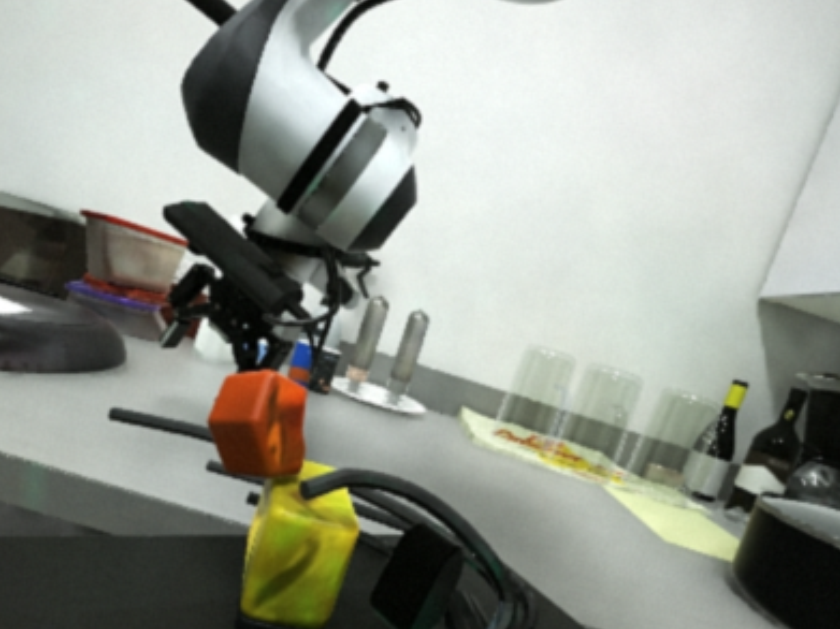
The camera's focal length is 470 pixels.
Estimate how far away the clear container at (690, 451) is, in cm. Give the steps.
Actual span ≈ 21.6 cm
Edges: (655, 502), (699, 395)
Span in pixels = sqrt((699 - 655)^2 + (502 - 395)^2) = 116 px
Depth = focal length * actual span / span in pixels = 470 * 21.6 / 116 = 87.5 cm
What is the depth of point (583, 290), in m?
1.11
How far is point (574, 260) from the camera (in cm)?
110.3
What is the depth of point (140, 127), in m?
1.07
